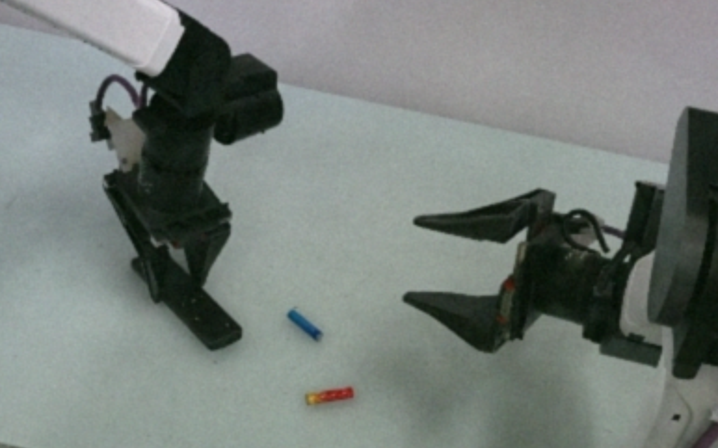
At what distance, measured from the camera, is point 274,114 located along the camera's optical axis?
2.960ft

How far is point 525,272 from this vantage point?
0.762 metres

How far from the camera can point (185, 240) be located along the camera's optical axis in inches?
35.91

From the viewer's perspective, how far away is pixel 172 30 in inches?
30.23

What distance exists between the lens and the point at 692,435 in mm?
495

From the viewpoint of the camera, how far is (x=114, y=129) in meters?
0.945

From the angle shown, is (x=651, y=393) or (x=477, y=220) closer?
(x=651, y=393)

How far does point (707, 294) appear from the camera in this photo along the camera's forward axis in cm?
42.6

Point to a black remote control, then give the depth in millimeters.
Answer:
(209, 331), 926 millimeters

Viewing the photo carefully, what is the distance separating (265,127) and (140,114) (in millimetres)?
122

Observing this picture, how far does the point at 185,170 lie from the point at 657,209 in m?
0.398

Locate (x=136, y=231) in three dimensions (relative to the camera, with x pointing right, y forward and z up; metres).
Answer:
(-0.203, 0.917, -0.007)

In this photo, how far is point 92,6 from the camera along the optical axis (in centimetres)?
71.7

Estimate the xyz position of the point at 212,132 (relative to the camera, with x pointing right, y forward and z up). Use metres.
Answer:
(-0.126, 0.866, 0.078)

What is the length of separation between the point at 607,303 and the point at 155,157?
404mm

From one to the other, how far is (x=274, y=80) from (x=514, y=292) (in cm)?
29.5
